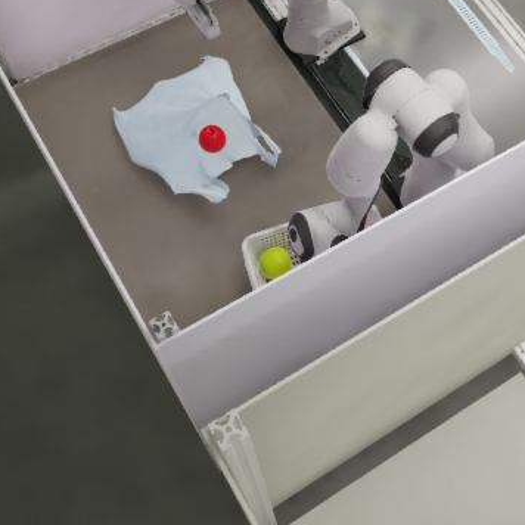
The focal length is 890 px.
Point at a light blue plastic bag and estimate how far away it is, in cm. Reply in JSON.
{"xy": [155, 127], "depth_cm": 233.6}
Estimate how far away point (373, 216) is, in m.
2.25
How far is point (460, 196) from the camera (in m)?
1.46
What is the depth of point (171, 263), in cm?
225.9
